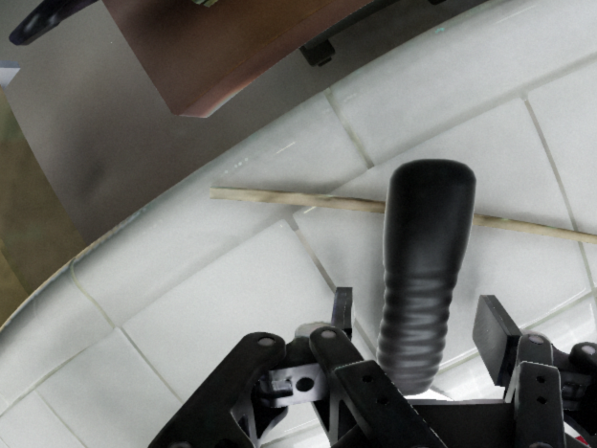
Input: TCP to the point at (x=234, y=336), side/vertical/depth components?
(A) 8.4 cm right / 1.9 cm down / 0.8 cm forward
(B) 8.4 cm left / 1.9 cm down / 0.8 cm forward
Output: B
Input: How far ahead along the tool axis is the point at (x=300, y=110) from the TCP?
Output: 0.9 cm
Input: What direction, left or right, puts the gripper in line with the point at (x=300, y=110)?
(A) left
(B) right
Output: A
